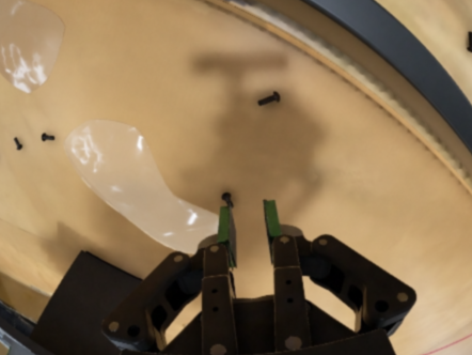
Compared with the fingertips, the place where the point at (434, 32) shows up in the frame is higher.
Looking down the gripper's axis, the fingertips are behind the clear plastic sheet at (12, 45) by 8.0 centimetres.
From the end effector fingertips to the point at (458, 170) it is 23.1 centimetres.
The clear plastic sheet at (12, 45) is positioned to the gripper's left.
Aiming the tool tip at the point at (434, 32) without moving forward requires 15.5 centimetres right and 14.2 centimetres up.
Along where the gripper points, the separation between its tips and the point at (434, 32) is 2.9 centimetres.
